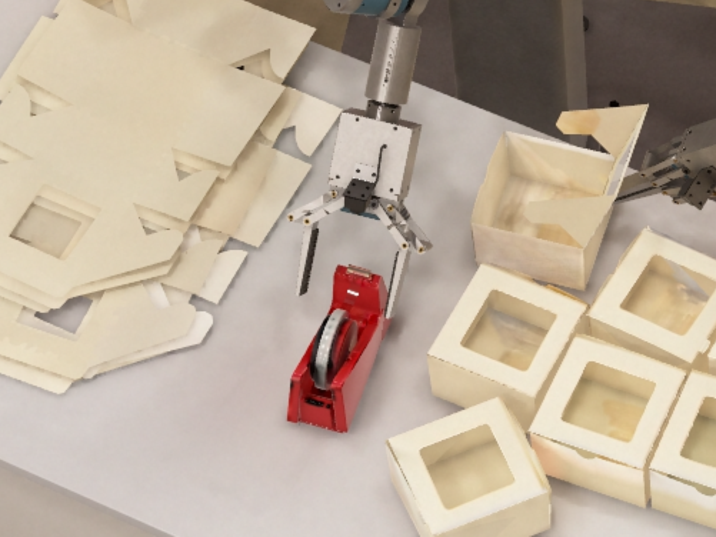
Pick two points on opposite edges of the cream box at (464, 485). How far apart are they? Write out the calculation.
Real size: about 15.3 cm
Edges: (406, 508), (537, 457)
Apparent size = sqrt((537 - 406)^2 + (508 - 457)^2) = 141 px
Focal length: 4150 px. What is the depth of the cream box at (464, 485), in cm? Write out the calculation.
Depth = focal length * real size / apparent size = 4150 * 15.3 / 141 = 450.3 cm
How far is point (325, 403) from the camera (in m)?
4.492
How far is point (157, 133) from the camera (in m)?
4.734
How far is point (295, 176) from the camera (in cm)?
470.7
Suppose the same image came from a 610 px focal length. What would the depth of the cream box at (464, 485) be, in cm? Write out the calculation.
Depth = focal length * real size / apparent size = 610 * 15.3 / 141 = 66.2 cm
